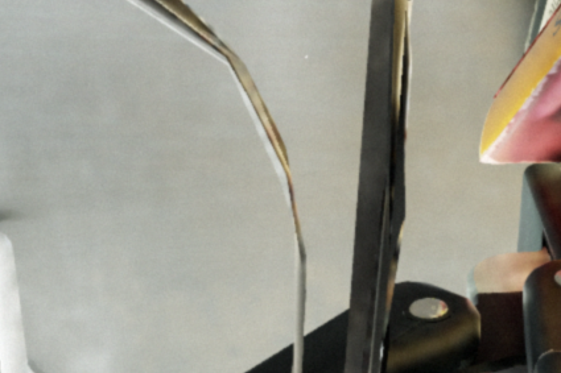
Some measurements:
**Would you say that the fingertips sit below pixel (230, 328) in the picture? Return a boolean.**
False

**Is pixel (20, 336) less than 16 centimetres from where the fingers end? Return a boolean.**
True

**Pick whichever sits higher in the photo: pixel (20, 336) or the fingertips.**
The fingertips

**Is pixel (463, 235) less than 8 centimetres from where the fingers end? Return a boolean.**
False

